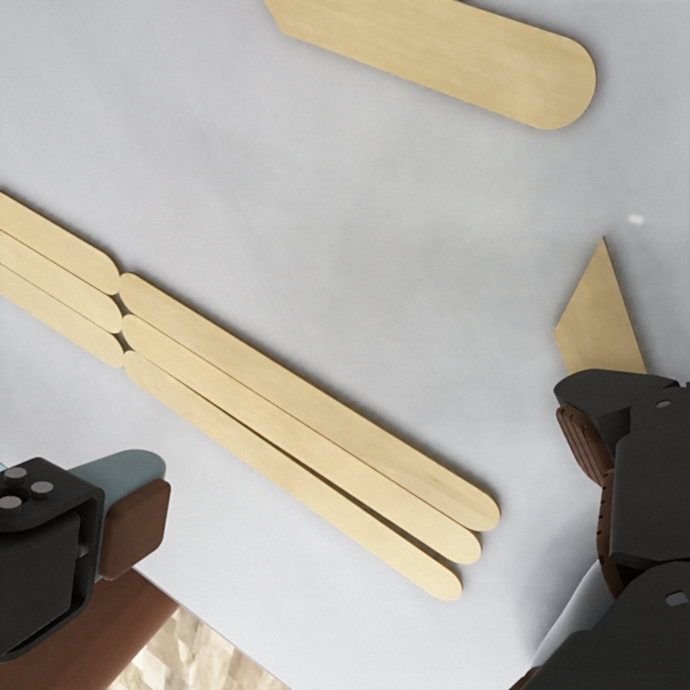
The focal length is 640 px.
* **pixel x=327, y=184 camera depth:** 16.8 centimeters.
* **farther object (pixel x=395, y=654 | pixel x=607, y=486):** Pixel x=395, y=654.
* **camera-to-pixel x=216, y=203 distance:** 19.1 centimeters.
